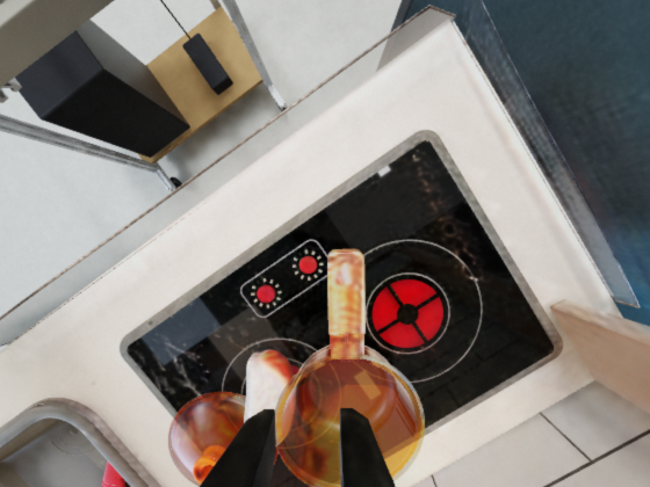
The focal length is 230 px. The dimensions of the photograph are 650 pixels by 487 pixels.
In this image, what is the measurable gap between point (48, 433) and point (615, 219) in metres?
0.674

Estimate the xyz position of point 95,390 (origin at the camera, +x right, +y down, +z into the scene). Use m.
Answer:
(-0.177, 0.115, 0.183)

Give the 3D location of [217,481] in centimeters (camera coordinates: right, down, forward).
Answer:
(-3.4, 7.7, 7.3)

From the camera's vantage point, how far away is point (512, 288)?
0.507 ft

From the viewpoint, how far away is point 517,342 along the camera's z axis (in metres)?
0.158

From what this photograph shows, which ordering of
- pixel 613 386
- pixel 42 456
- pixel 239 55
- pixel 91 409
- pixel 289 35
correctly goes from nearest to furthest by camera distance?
1. pixel 613 386
2. pixel 91 409
3. pixel 42 456
4. pixel 239 55
5. pixel 289 35

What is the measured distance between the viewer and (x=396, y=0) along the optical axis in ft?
2.375

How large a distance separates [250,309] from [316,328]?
1.98 inches

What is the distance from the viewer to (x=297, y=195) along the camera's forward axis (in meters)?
0.161

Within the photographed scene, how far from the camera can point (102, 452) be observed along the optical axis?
0.592 feet

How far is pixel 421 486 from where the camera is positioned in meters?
0.173

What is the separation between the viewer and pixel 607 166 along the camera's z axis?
0.224m

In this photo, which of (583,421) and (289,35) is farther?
(289,35)

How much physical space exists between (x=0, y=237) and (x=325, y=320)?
1.352 meters

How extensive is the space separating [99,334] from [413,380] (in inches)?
9.47

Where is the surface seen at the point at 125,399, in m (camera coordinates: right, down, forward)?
(-0.154, 0.123, 0.182)

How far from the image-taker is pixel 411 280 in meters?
0.158

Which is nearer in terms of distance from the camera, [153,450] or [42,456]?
[153,450]

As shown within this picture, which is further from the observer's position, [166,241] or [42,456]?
[42,456]

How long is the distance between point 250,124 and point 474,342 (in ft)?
2.822

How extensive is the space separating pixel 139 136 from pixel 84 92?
0.543 feet

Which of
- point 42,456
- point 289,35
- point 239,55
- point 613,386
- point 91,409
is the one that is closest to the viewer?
point 613,386

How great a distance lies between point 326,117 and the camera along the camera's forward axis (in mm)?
155
